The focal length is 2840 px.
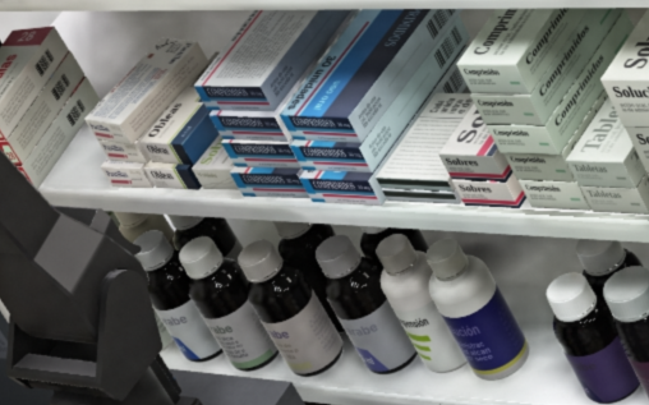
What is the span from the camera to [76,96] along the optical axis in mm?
2318

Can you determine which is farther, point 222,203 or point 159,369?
point 222,203

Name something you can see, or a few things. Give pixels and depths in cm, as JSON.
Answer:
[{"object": "flat white carton", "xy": [128, 124], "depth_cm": 217.2}, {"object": "grey green carton", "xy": [590, 32], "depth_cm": 192.7}, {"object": "long blue carton", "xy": [389, 56], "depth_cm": 205.4}]

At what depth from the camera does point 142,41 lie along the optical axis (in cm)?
238.8

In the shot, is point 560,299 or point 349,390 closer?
point 560,299

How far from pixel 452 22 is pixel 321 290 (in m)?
0.291

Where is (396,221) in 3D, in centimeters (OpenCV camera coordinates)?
(5.2, 1.4, 205.1)

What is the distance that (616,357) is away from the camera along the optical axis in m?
2.074

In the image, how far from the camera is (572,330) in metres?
2.060

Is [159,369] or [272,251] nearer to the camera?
[159,369]

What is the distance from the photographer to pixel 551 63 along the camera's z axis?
1.893 m

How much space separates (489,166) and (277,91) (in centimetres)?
19.3

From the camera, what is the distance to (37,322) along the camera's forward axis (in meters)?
1.704

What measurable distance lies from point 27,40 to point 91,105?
0.077 metres

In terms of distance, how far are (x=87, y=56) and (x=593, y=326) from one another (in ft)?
1.871

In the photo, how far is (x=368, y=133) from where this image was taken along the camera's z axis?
2033 millimetres

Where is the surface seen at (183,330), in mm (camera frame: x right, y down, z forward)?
(-116, 105, 2341)

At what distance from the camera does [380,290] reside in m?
2.203
